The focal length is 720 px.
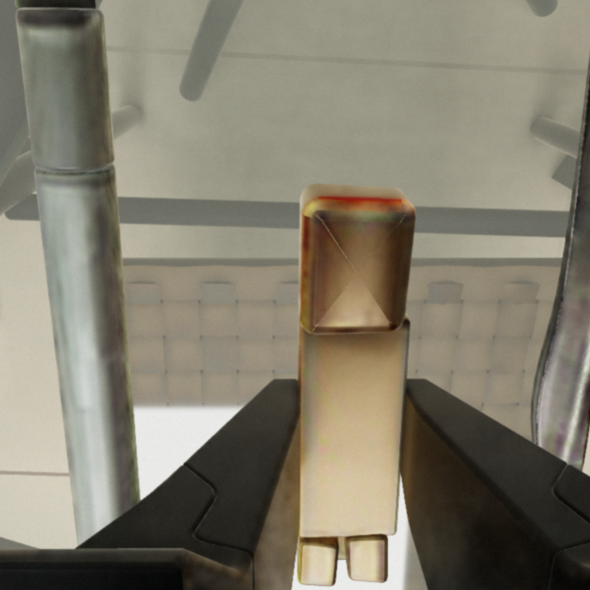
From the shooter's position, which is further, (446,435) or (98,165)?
(98,165)

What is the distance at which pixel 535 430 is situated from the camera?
0.457 ft

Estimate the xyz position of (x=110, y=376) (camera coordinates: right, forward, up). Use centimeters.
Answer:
(-3.2, 12.3, -1.4)

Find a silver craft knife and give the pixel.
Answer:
(63, 73)

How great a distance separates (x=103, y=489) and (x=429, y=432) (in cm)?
6.8

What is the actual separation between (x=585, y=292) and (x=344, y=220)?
58 millimetres

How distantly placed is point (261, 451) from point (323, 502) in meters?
0.03

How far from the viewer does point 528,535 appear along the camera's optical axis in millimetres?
64

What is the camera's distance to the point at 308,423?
0.343 ft

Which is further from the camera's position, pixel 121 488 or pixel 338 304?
pixel 121 488

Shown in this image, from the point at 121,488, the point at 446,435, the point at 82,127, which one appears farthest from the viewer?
the point at 121,488

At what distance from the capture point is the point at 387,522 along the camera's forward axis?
0.11 meters

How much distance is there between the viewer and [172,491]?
0.228 feet

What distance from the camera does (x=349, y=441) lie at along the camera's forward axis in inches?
4.16

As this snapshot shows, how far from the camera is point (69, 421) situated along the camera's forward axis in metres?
0.13

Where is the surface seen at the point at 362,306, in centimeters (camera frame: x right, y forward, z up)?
(0.9, 9.4, -0.2)

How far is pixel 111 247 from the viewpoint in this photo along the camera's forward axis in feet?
0.38

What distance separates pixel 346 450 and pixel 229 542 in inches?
1.89
